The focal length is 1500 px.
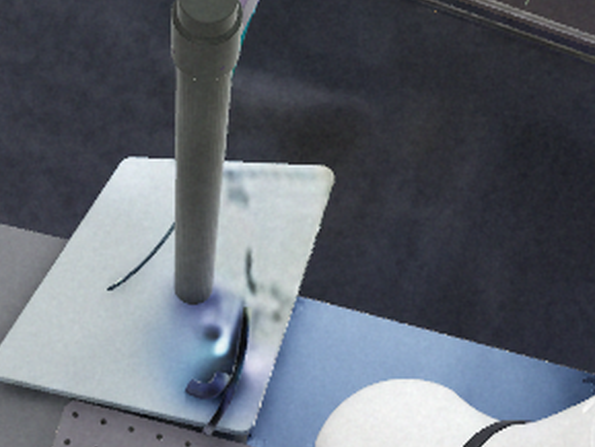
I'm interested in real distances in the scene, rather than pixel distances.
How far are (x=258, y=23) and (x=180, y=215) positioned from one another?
1190 millimetres

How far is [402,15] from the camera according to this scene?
2323 millimetres

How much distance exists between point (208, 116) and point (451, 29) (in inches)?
55.24

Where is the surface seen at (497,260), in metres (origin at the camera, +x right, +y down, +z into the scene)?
(0.288, 0.054, 2.187)

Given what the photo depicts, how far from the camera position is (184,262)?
122.8 centimetres

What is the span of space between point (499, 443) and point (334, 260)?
134.2cm

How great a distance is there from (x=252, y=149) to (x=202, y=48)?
4.398ft

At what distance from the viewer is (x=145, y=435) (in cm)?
128.9

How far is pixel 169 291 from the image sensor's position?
1.326 m

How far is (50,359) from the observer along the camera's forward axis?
50.98 inches

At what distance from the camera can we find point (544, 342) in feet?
7.044

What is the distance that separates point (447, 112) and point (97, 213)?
1016mm

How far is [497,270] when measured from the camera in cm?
218.1

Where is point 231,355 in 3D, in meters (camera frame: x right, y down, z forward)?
(-0.058, 0.115, 1.307)

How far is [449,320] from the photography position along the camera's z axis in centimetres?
214.6

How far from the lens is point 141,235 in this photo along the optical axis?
4.410 feet

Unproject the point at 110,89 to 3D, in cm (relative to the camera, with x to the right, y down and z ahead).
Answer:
(-27.9, -19.9, 222.9)
